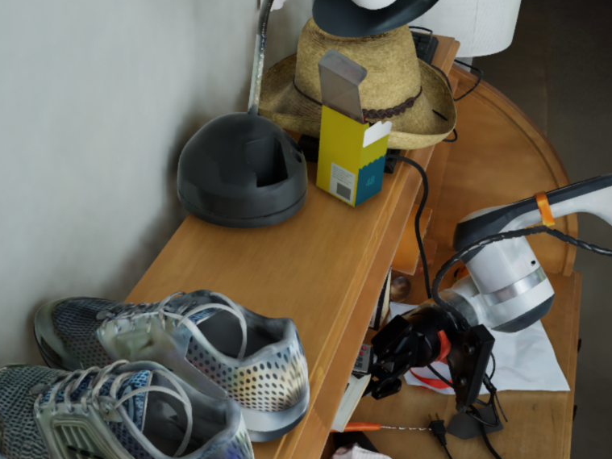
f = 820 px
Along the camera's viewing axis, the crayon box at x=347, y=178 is 40 inches out.
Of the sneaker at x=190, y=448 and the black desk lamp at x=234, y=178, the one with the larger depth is the black desk lamp.
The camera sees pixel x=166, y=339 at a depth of 27 inches.
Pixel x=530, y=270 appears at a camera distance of 47 inches.
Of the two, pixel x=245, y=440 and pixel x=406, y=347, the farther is pixel x=406, y=347.
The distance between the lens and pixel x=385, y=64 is 44 inches.
